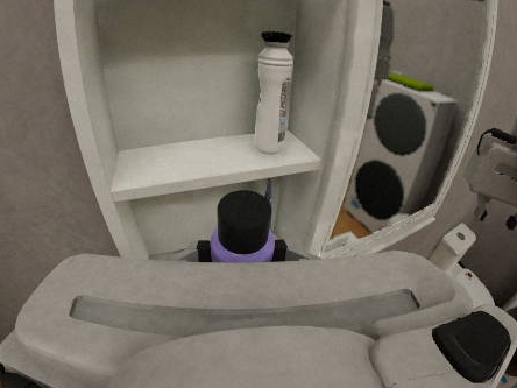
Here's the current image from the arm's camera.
true width of the white facial cleanser at <278, 66>	31 mm
the mirror cabinet door at <373, 197> depth	373 mm
depth of the white facial cleanser at <278, 66>	249 mm
